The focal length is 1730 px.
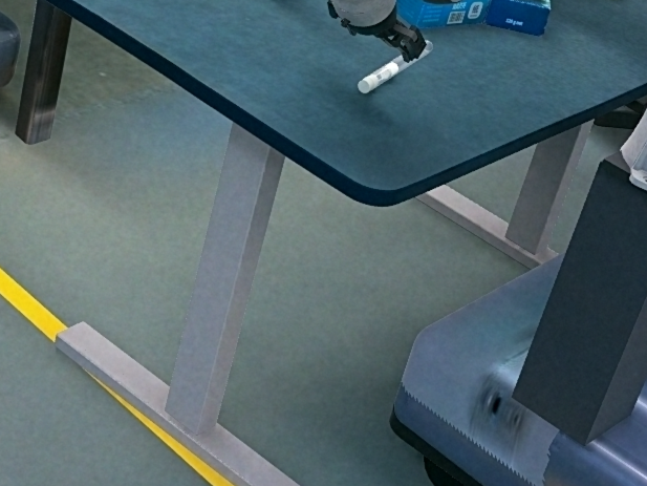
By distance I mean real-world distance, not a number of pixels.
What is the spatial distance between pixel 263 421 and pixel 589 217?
0.776 metres

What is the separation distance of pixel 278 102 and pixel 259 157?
0.215m

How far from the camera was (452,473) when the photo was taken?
9.465 ft

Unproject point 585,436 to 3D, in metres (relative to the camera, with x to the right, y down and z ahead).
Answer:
(0.399, 0.294, 2.668)

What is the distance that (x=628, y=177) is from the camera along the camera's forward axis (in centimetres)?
247.2

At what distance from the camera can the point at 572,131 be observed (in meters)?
3.529

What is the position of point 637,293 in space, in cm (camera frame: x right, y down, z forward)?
(45.2, 7.3, 253.6)

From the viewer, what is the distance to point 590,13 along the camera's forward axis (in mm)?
2957

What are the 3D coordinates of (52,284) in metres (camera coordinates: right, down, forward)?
(-0.508, 0.079, 3.230)

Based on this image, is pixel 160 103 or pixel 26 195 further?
pixel 160 103

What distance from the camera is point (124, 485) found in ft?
9.221

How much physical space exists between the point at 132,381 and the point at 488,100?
0.836 meters

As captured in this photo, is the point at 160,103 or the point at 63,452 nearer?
the point at 63,452

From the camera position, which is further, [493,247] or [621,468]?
[493,247]

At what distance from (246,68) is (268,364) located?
0.835 m

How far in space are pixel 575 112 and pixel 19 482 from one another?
104.8 centimetres

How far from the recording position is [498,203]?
12.771ft

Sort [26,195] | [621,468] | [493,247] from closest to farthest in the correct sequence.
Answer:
[621,468] → [26,195] → [493,247]

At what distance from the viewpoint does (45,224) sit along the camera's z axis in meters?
3.395

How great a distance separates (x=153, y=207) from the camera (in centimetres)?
354.1

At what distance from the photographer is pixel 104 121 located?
12.430ft

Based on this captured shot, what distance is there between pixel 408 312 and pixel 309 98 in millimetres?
1049

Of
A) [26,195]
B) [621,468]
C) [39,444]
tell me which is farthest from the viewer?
[26,195]
